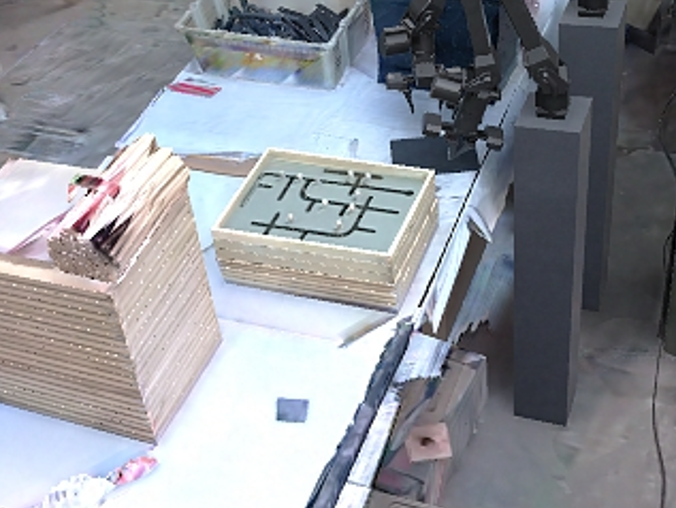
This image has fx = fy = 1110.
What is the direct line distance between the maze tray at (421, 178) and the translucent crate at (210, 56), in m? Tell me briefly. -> Looks like 0.93 m.
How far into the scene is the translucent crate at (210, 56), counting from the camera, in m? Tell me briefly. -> Looks like 3.08 m.
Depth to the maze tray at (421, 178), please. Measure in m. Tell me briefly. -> 2.43 m from the camera.
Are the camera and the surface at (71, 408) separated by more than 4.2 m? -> nope
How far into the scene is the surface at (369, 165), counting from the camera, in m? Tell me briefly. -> Somewhere near 2.46 m.
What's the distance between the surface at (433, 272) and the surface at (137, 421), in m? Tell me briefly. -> roughly 0.76 m
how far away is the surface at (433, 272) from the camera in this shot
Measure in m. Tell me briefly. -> Around 2.47 m.
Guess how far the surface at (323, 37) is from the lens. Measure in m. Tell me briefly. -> The camera is 3.08 m from the surface at (323, 37).
